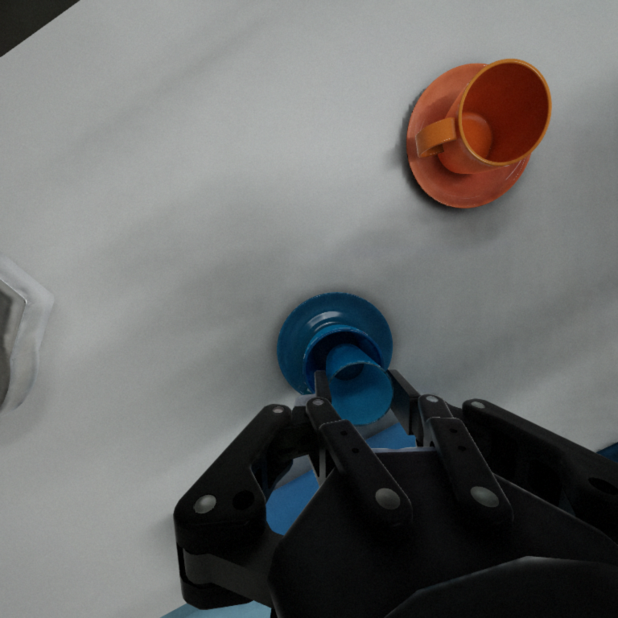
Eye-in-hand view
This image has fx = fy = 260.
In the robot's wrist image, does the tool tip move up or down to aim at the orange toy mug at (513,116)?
Shift up, then it points at the orange toy mug at (513,116).
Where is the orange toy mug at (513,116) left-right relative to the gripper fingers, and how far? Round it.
About 11 centimeters to the right, I think.
